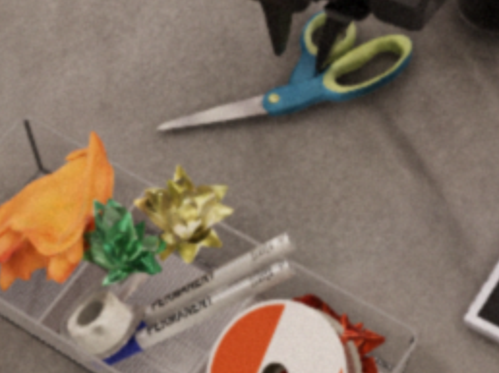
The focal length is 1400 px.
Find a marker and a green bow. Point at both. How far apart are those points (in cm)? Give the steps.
Marker: at (167, 306), depth ≈ 93.8 cm
Green bow: at (124, 254), depth ≈ 90.8 cm
Gap across the image ≈ 4.5 cm
Depth gap = 93.8 - 90.8 = 3.0 cm
Distance = √(gap across the image² + depth gap²) = √(4.5² + 3.0²) = 5.4 cm
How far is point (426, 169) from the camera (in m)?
1.024
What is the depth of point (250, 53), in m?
1.096
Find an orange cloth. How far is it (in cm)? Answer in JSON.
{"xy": [55, 209], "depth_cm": 94.3}
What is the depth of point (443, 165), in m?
1.025
